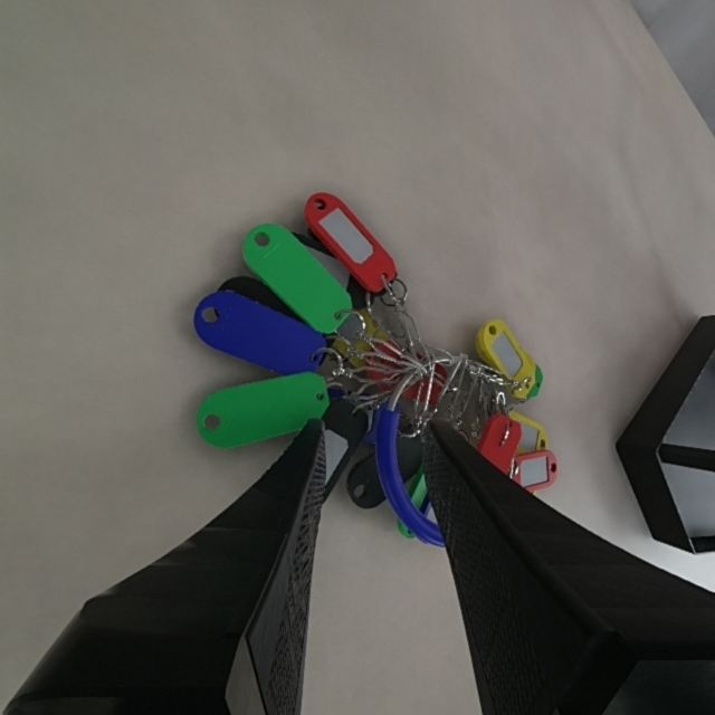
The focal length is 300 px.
What is the vertical displacement of the spot at pixel (x=339, y=341) from the gripper axis in the gripper's own frame? In mm, please. Digits only. Count down as positive.
Answer:
-22
The spot at pixel (x=464, y=404) sideways from the fingers: how far? In mm, please. Digits only. Count left as positive.
Answer:
-48
How much farther forward along the gripper's axis is the spot at pixel (x=339, y=341) than the fingertips? In mm, please. Digits only.
Answer:
38
Should the TCP slide left or right to align with the spot at pixel (x=339, y=341)?
Answer:
left
Is the arm lined up on the spot at pixel (x=324, y=257), give or take 30 mm? Write 1 for yes and 0 for no.
Answer:
0
